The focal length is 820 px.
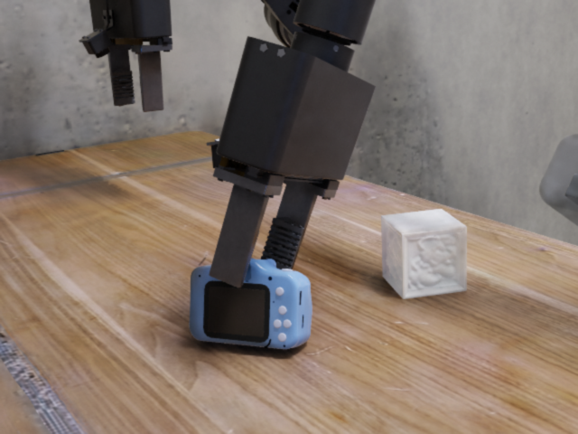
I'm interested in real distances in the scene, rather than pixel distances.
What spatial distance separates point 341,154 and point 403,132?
1028 millimetres

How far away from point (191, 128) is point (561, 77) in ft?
2.85

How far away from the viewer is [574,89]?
5.931ft

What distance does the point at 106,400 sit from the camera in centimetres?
50.3

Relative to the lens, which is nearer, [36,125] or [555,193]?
[555,193]

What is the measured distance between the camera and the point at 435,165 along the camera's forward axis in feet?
5.42

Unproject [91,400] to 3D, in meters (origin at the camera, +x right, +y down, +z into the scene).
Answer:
(-0.121, 0.112, 0.504)

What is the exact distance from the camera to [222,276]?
532mm

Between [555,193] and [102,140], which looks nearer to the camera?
[555,193]

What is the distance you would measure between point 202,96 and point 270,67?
2.949 ft

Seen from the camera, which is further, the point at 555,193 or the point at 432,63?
the point at 432,63

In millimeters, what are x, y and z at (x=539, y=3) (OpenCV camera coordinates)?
(518, -442, 1704)

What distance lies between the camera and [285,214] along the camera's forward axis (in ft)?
1.98

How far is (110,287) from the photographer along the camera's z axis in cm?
68.7

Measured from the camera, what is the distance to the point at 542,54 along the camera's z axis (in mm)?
1737

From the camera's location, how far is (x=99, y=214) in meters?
0.91

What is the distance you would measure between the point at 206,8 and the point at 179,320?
83.7cm
